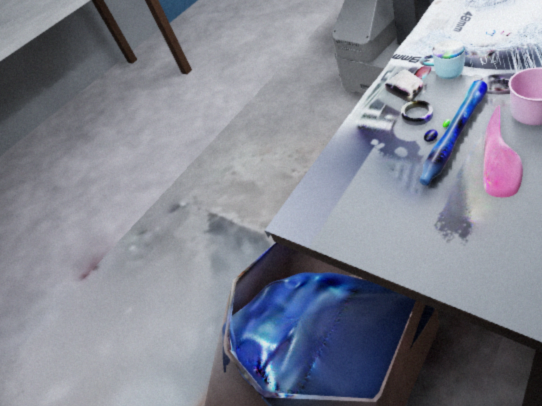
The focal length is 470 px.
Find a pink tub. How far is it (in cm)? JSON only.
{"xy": [531, 85], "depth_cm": 101.3}
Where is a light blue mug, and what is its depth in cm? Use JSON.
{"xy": [443, 67], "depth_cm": 112.6}
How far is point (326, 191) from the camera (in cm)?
99.5
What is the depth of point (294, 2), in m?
3.31
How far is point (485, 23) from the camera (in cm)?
128.5
